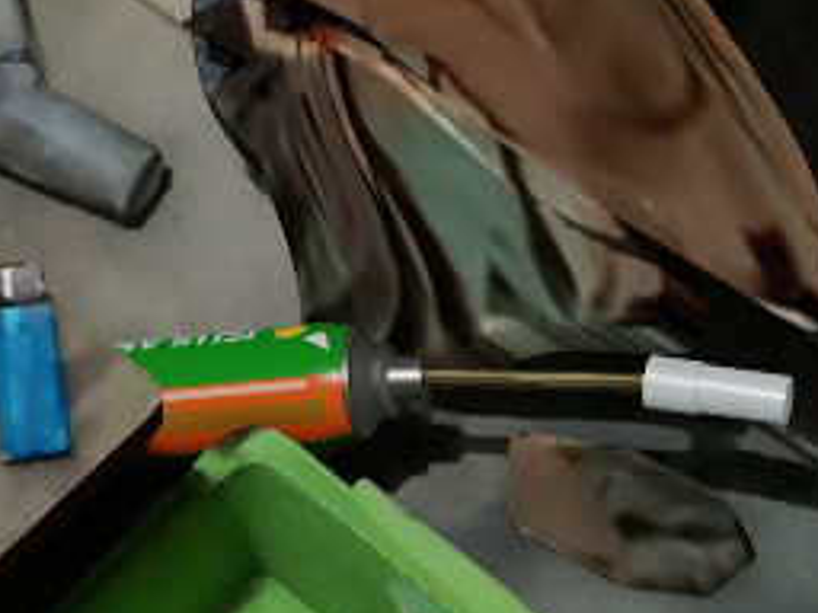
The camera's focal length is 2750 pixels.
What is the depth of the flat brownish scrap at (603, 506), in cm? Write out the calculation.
Actual span ≈ 11.4 cm
Edge pixels: (508, 463), (742, 571)
Apparent span = √((742 - 508)² + (571 - 463)²) = 258 px
Distance from the camera = focal length · actual span / apparent span = 2750 · 11.4 / 258 = 121.5 cm
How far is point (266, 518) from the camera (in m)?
1.15
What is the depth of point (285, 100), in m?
1.15
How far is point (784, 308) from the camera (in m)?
1.09
